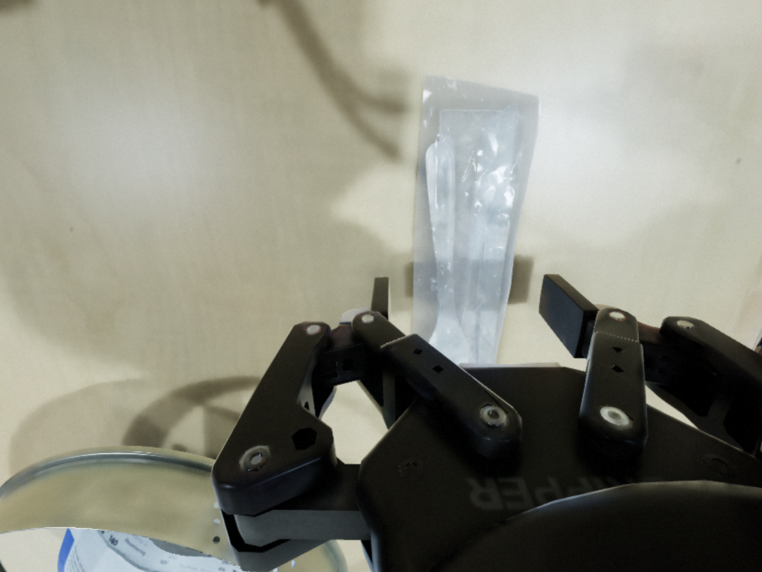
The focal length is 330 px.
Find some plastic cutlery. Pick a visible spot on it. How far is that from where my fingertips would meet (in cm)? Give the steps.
Where the fingertips would meet: at (462, 286), depth ≈ 17.0 cm
Plastic cutlery: at (454, 245), depth ≈ 16.2 cm
Forward = object depth − fingertip depth = 16.2 − 17.0 = -0.8 cm
Right of the fingertips ≈ -0.5 cm
Down from the fingertips ≈ -2.1 cm
Straight-line distance = √(forward² + right² + down²) = √((-0.8)² + (-0.5)² + (-2.1)²) = 2.3 cm
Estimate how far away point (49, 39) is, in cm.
14.2
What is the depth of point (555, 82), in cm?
14.5
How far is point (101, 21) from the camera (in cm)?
13.9
